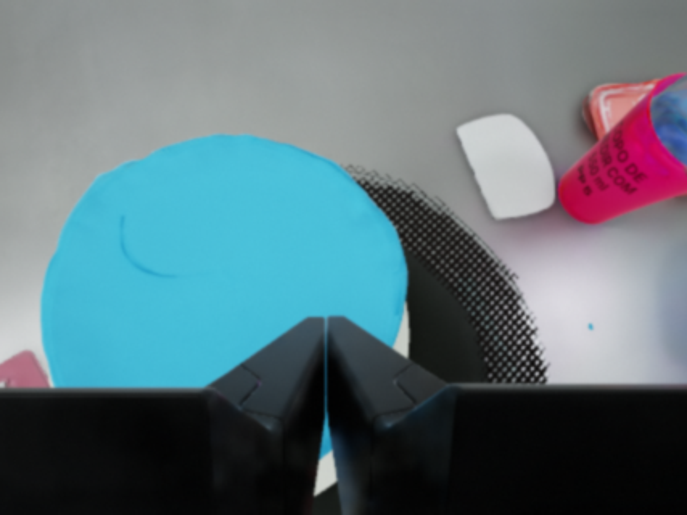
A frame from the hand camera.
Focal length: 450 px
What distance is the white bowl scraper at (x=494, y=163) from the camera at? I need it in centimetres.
45.3 cm
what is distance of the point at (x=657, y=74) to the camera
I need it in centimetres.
52.9 cm
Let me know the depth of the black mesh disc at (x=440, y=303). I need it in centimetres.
30.0 cm
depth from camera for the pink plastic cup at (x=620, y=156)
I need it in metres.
0.372 m
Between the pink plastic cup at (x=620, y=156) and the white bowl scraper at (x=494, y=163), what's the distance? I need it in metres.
0.109 m
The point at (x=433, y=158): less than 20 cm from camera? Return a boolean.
false
